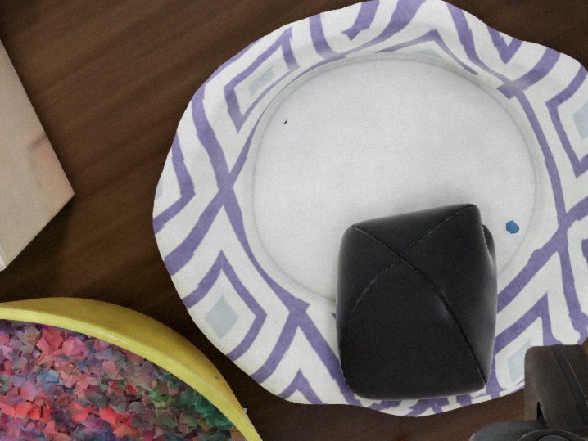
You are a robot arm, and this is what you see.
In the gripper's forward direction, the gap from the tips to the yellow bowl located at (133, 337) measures 88 millimetres.
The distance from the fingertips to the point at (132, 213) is 191 millimetres.
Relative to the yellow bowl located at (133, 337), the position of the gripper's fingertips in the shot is lower.
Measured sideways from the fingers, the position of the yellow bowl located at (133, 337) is 106 millimetres to the left.
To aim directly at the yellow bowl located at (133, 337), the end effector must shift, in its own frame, down.
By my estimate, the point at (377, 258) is 282 millimetres from the camera.
